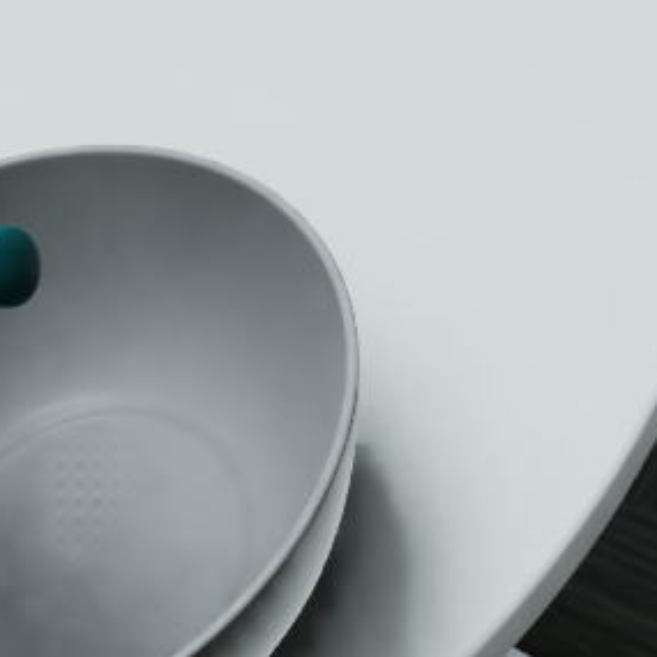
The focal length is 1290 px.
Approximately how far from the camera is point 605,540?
1137mm

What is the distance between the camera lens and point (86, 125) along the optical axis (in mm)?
462

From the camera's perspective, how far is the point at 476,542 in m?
0.32

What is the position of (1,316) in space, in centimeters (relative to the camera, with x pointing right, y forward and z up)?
(-9.4, 36.2, 0.3)

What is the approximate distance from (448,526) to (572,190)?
12.0 centimetres

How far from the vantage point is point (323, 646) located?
0.31 m

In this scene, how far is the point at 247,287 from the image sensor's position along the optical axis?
1.104 ft

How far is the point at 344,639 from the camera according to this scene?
30.9 centimetres

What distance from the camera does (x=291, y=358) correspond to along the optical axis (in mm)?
330

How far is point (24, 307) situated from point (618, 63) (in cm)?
20.5

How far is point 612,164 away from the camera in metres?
0.39

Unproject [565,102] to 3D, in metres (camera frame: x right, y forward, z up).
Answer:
(0.074, 0.416, 0.071)

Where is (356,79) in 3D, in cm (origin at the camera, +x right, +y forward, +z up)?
(0.9, 44.6, 8.6)

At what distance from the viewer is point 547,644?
3.558 feet

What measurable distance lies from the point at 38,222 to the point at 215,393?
6.8 centimetres
